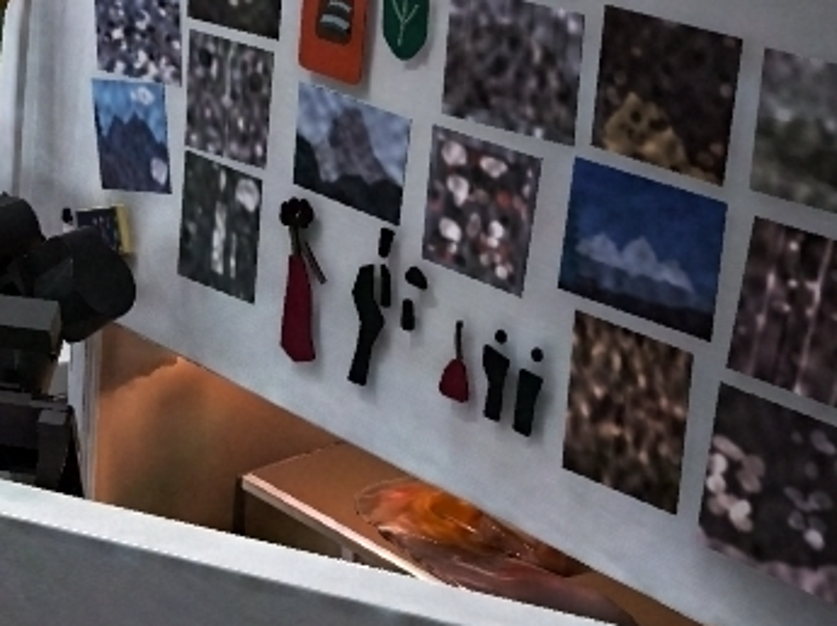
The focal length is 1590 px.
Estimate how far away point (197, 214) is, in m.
1.148
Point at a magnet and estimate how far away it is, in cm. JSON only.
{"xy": [297, 285], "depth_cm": 107.7}
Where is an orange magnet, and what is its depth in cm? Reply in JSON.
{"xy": [340, 15], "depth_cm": 99.9}
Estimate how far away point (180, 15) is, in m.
1.124
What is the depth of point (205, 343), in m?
1.171
